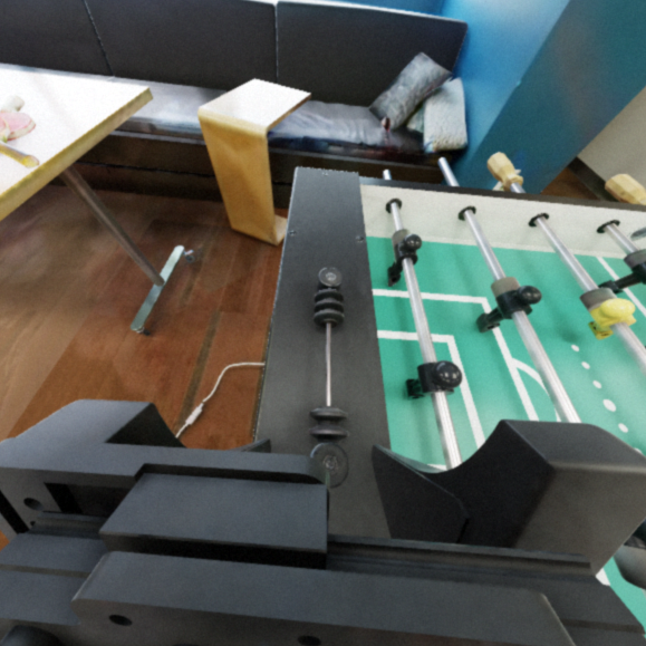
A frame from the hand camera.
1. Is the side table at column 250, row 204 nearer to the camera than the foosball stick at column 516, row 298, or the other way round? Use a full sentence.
Of the two, the foosball stick at column 516, row 298 and the side table at column 250, row 204, the one nearest the camera is the foosball stick.
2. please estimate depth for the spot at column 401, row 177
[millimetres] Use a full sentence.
From the viewpoint of this photo, the spot at column 401, row 177 is 1449 mm away.
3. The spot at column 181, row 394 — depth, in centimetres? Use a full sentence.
From the lens, the spot at column 181, row 394 is about 95.5 cm away.
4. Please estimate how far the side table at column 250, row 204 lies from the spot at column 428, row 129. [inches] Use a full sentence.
The 3D distance between the side table at column 250, row 204 and the spot at column 428, row 129 comes to 44.3 in.
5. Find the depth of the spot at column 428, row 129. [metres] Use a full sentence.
The camera is separated from the spot at column 428, row 129 by 1.277 m.
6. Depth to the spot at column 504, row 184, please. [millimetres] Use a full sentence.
In this image, the depth of the spot at column 504, row 184 is roughly 524 mm.
